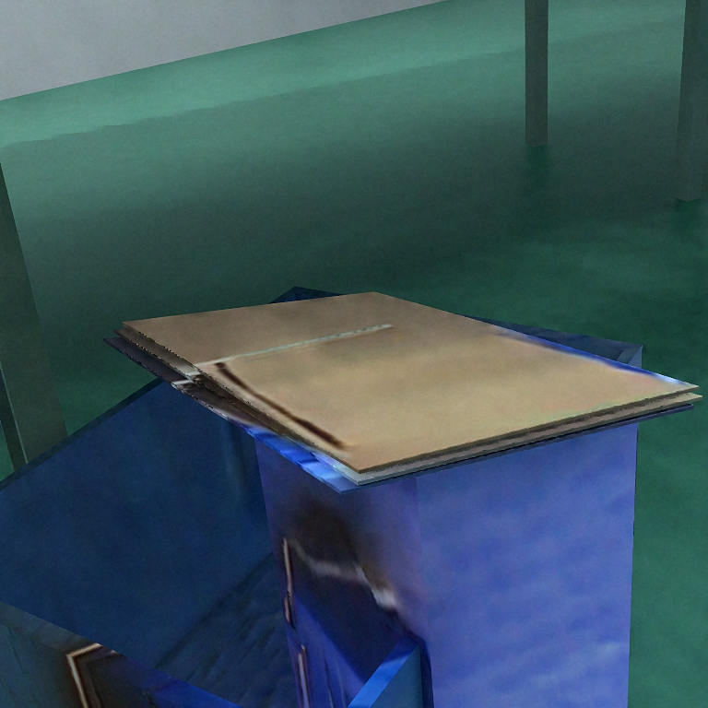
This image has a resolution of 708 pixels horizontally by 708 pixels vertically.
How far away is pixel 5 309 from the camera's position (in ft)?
2.857

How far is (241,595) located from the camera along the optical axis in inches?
44.40

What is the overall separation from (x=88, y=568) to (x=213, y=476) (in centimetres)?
18.0

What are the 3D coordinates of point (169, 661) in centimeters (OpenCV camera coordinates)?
(-19.0, 31.6, 104.5)

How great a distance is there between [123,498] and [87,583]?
0.083 meters

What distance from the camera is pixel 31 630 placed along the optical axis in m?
0.673

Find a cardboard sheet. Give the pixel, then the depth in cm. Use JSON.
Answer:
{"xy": [398, 381], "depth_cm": 58.3}

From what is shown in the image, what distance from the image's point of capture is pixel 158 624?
103.3 centimetres

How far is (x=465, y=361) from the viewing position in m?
0.605

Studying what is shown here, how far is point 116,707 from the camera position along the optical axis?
0.645 m

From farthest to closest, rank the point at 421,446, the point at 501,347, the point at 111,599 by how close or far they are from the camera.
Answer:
the point at 111,599
the point at 501,347
the point at 421,446

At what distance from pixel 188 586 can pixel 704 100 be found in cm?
154.1

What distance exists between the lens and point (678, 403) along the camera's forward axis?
1.881ft

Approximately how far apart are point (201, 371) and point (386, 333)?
0.395 feet

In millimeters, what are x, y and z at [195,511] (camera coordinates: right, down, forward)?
(-164, 163, 1054)

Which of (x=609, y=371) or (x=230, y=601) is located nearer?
(x=609, y=371)

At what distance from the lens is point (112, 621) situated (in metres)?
0.972

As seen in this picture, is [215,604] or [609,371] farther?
[215,604]
